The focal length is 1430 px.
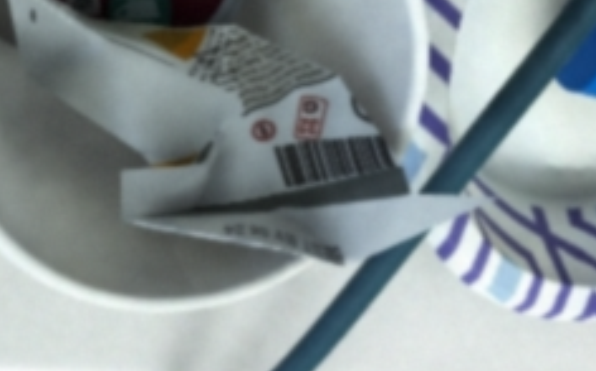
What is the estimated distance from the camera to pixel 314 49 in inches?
11.59

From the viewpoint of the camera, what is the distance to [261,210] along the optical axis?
26.2cm

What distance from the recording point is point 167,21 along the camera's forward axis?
30.7 cm

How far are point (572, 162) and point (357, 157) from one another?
6.81 inches

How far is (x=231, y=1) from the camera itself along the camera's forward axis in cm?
31.1

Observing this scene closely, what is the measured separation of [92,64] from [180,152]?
27 millimetres

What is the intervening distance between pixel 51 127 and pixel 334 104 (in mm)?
74

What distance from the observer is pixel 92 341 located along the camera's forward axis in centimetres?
39.1

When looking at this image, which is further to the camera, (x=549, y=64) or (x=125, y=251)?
(x=549, y=64)

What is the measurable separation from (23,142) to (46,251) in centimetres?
4.5

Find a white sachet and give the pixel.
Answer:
(185, 97)

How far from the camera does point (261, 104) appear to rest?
0.272m

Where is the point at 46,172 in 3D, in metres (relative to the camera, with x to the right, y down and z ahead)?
(-0.050, -0.003, 0.288)

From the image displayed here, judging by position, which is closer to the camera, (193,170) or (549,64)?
(193,170)

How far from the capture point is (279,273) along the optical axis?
0.874 ft

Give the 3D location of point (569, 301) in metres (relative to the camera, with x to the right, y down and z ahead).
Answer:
(0.075, 0.032, 0.392)

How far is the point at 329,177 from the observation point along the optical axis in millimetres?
262
